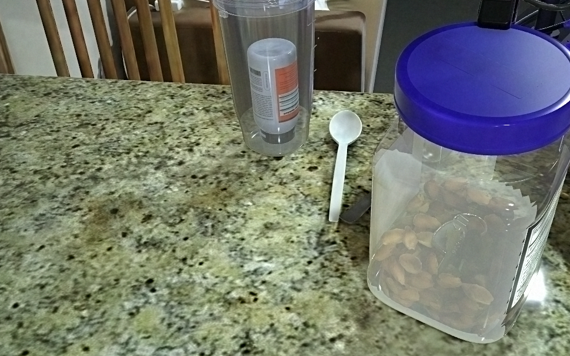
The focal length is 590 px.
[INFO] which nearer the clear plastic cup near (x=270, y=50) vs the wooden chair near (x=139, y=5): The clear plastic cup
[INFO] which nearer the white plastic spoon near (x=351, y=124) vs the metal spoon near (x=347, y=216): The metal spoon
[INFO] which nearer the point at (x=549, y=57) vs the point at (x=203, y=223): The point at (x=549, y=57)
